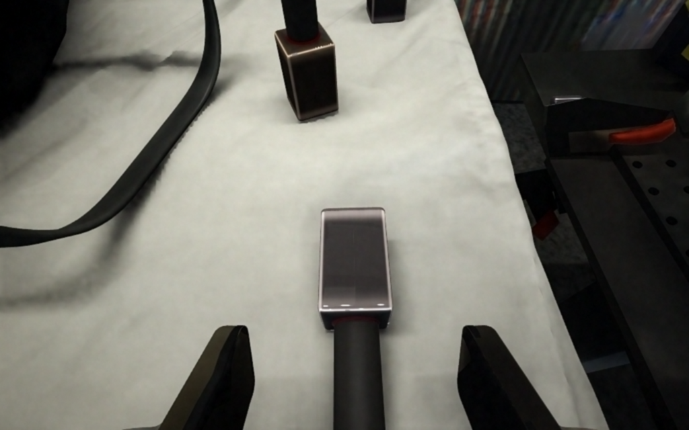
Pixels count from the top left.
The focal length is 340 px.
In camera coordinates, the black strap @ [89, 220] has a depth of 0.15 meters.
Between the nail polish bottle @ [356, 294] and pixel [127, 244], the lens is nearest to the nail polish bottle @ [356, 294].
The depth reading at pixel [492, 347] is 0.07 meters.
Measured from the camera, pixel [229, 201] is 0.18 meters away.
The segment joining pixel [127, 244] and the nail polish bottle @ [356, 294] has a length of 0.12 meters.
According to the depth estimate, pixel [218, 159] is 0.19 meters from the camera.
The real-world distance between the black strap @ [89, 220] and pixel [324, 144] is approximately 0.12 meters.
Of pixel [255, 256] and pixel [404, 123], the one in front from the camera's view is pixel [255, 256].
